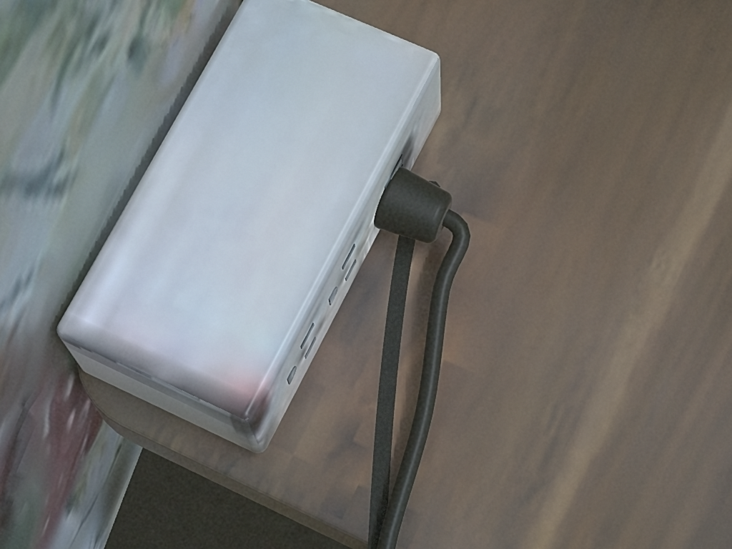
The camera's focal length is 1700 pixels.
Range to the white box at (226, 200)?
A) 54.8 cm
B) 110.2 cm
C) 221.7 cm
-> A
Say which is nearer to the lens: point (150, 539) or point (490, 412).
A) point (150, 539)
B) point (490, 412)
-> B
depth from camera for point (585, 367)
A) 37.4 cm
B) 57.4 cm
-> B
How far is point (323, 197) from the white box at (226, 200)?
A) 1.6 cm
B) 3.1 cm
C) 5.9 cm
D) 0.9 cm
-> B
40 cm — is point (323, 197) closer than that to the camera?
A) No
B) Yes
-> A
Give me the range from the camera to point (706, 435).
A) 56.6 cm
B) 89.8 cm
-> A
